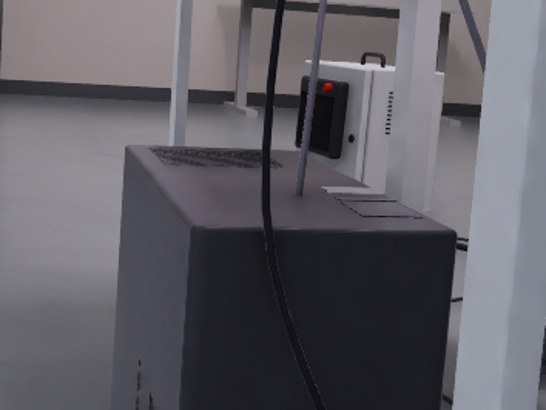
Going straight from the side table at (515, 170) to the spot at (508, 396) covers 9.3 centimetres.
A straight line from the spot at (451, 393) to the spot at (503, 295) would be 129.4 centimetres long.
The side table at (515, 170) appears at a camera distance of 43.3 centimetres.
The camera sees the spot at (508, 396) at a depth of 44.3 centimetres.
